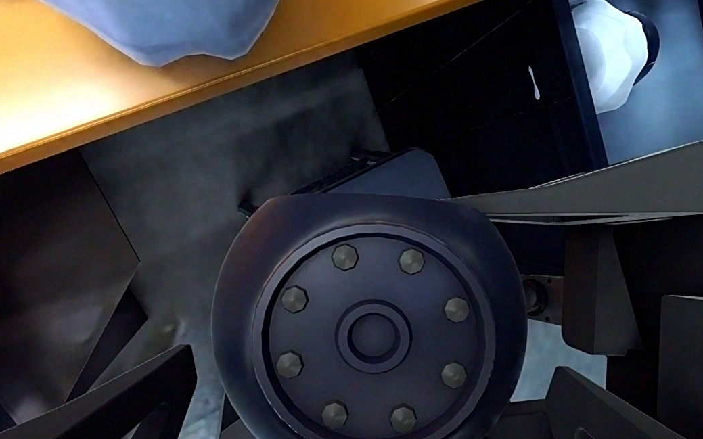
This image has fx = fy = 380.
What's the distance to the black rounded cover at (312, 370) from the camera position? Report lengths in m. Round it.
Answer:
Roughly 0.09 meters.
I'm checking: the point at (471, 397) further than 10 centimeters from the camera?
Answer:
No.
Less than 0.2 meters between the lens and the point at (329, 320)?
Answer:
Yes.
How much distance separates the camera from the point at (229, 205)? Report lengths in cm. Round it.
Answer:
Around 94 centimeters.
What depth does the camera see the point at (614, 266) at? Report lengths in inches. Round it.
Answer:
6 inches from the camera.
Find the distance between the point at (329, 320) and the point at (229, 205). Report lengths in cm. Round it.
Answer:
About 90 centimeters apart.
